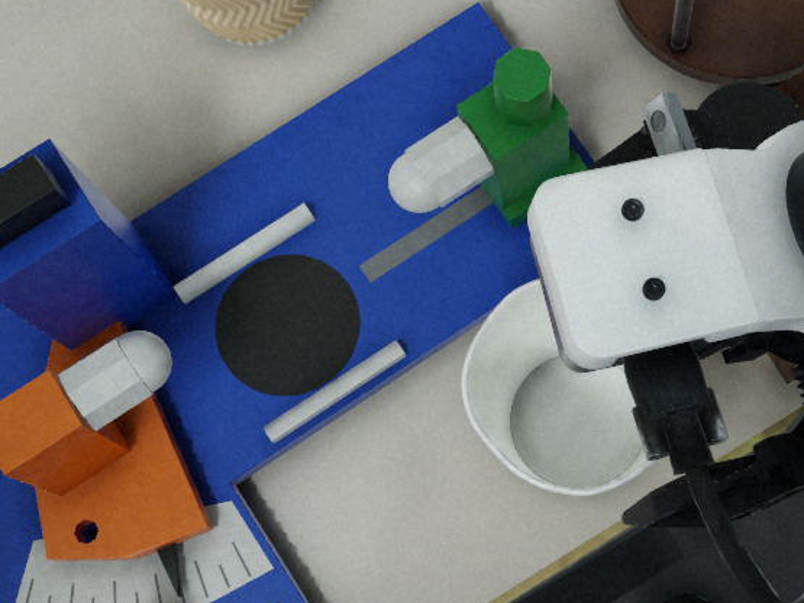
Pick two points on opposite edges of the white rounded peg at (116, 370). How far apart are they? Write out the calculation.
Physical size ≈ 2.2 cm
Opposite edges: (101, 346), (138, 404)
Size in the image = √((138 − 101)² + (404 − 346)²) = 69 px
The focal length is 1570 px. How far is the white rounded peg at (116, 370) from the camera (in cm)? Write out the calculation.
Depth = focal length × physical size ÷ size in the image = 1570 × 2.2 ÷ 69 = 50.1 cm
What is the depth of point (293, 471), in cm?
58.2
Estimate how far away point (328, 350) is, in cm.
58.1
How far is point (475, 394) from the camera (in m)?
0.515
